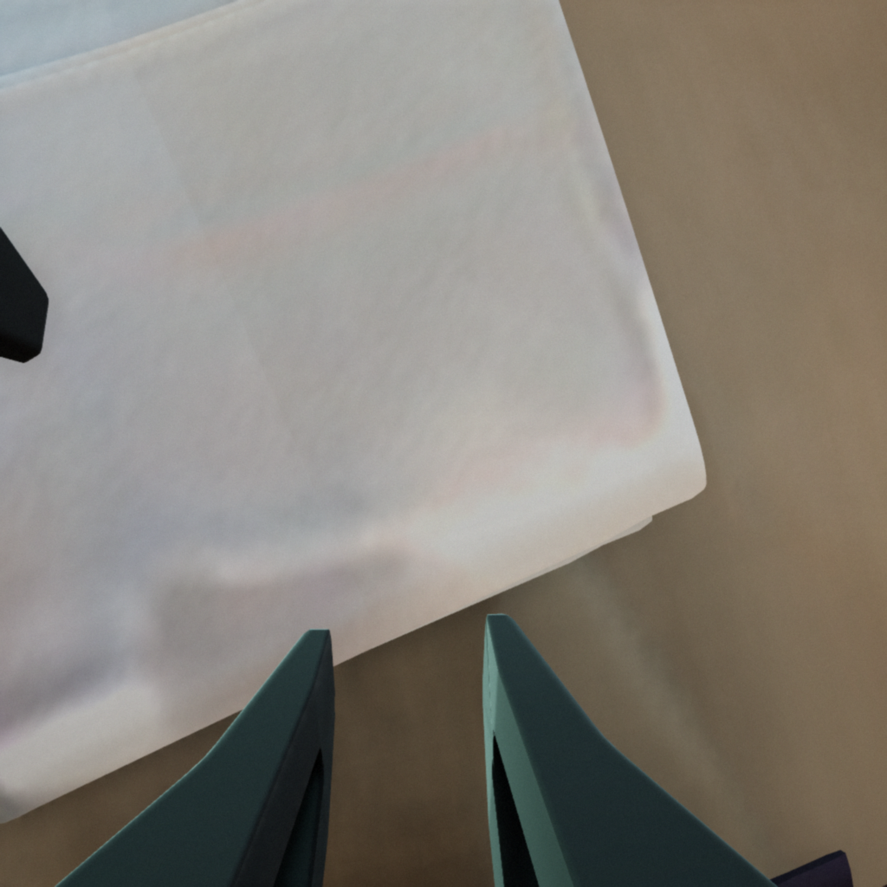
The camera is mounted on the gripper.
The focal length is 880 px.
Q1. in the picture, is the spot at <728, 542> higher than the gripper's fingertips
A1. Yes.

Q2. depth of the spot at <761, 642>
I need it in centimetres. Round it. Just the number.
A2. 24

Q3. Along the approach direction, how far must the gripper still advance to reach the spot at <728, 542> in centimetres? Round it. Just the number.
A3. 11

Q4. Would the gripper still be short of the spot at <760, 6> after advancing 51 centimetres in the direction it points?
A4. No.

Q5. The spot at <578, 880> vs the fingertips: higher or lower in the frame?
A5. Lower.

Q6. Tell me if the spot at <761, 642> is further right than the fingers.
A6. Yes.

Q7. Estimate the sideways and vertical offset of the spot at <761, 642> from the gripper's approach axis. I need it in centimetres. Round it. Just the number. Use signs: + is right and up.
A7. [9, -8]

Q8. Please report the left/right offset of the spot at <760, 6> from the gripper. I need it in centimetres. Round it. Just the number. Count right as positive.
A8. 11

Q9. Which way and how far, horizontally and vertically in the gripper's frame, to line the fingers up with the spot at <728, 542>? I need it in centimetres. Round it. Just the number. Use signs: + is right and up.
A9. [9, -6]

